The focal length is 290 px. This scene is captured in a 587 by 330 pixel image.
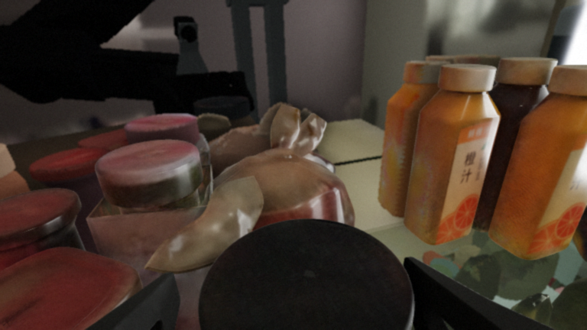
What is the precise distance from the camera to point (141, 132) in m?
0.203

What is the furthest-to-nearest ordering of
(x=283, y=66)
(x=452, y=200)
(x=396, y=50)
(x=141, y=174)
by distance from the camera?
(x=452, y=200)
(x=396, y=50)
(x=283, y=66)
(x=141, y=174)

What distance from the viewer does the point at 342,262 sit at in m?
0.099

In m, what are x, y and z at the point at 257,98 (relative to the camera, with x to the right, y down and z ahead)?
(-0.027, -0.050, 0.219)

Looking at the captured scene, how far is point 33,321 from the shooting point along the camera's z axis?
10.9 centimetres

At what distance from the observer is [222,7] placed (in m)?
0.190

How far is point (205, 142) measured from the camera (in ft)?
0.720

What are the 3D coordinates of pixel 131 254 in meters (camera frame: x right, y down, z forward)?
(-0.092, 0.051, 0.164)

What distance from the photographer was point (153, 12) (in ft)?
0.588

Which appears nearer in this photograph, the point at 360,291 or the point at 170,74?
the point at 360,291

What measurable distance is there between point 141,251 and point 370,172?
20.1 cm

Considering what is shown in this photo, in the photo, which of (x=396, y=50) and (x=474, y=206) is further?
(x=474, y=206)

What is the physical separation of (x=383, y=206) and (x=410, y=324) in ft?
0.761

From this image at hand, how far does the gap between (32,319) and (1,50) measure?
15.0cm

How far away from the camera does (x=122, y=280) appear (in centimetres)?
12.4

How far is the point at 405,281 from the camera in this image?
9.1 cm

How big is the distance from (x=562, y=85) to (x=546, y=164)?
60 millimetres
